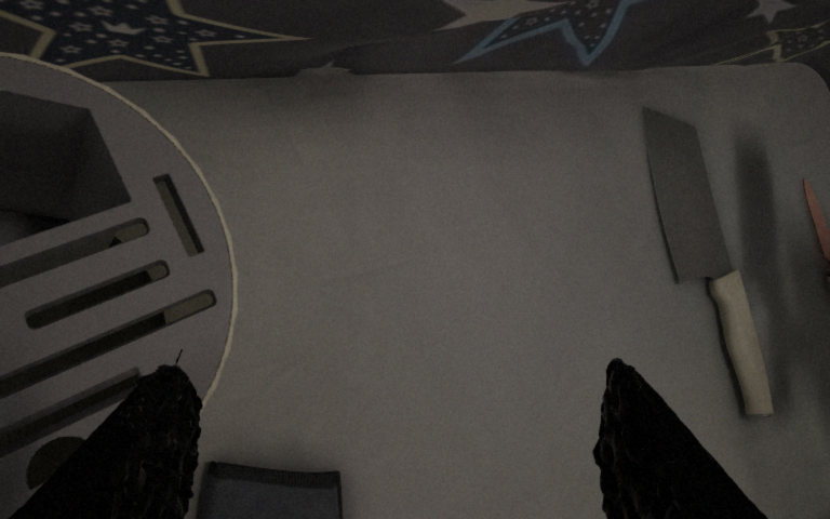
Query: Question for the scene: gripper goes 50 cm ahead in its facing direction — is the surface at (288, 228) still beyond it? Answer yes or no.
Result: no
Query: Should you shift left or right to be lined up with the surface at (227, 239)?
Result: left
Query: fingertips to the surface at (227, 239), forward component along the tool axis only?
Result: 10.5 cm
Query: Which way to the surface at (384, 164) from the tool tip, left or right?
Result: left
